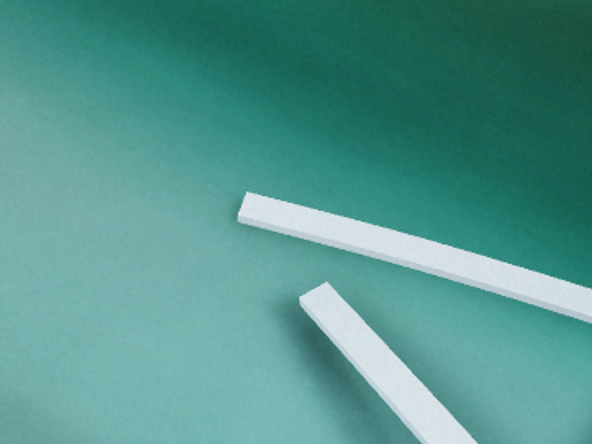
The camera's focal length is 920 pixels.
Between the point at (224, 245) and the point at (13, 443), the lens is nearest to the point at (13, 443).
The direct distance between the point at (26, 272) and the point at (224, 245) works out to 2.9 cm.
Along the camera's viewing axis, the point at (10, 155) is 15.2 cm out.
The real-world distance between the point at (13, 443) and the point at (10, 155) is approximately 5.0 cm.
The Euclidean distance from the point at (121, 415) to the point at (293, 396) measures 2.3 cm.
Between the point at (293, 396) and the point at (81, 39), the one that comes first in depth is the point at (293, 396).
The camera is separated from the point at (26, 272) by 13.8 cm.
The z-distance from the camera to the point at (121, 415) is 12.5 cm.
